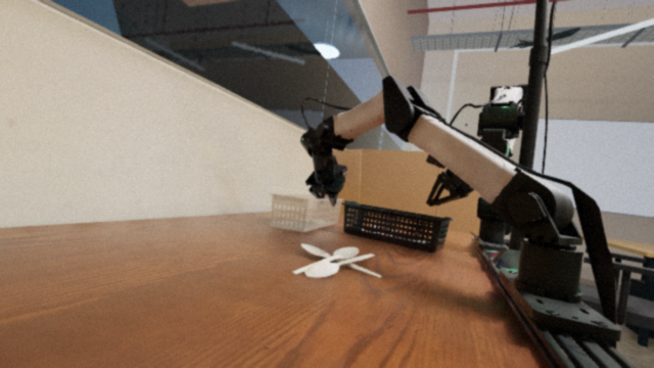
what is distance between the clear white plastic basket at [307, 215] and the black plastic basket at [411, 217]
I need it in cm. A rough figure will do. Write numbers in words. Answer: Twenty-seven centimetres
Estimate the distance between the camera and the clear white plastic basket at [307, 215]. I need it in cm. A rough figure will do. Write numbers in words. Answer: Seventy-nine centimetres
Which is closest to the camera between the black plastic basket at [411, 217] and the white spoon at [310, 272]? Answer: The white spoon
What is the depth value of the point at [250, 124]? I need it in cm. A rough figure will do. Write numbers in words. Answer: One hundred four centimetres
